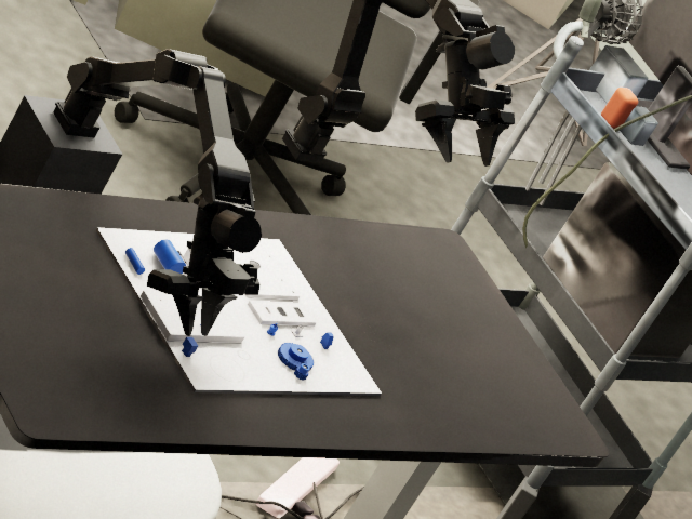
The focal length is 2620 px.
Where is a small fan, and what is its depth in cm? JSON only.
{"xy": [619, 9], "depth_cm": 573.4}
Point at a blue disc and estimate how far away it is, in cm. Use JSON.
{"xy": [287, 353], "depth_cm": 426.2}
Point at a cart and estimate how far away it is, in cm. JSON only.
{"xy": [646, 171], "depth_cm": 543.3}
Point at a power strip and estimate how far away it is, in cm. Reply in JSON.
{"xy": [283, 491], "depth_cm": 547.8}
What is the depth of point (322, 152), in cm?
483.3
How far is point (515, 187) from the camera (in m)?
5.87
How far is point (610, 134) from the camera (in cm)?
551.9
